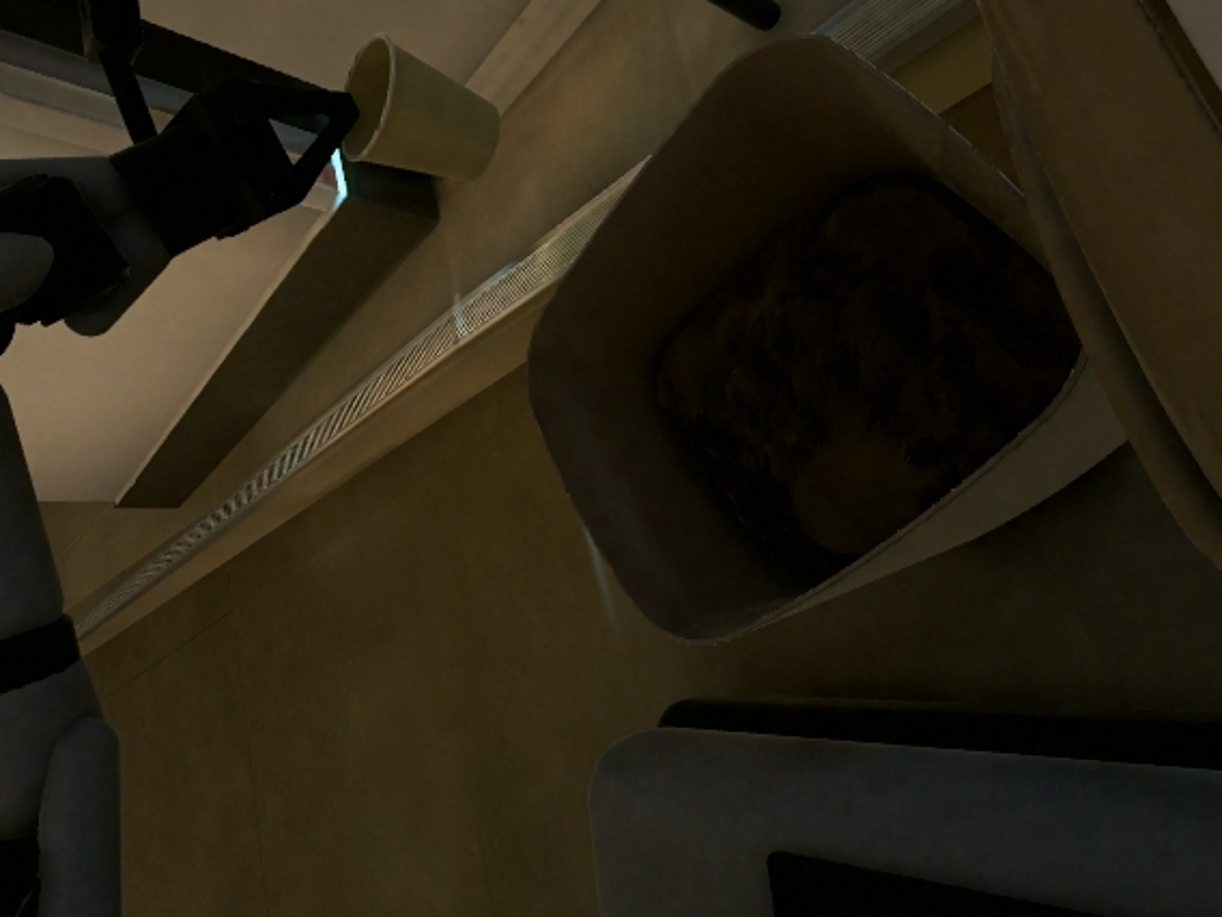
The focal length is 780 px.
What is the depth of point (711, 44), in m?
0.513
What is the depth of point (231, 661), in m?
1.352
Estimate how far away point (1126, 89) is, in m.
0.113
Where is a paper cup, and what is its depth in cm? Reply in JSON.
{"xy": [394, 108], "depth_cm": 42.3}
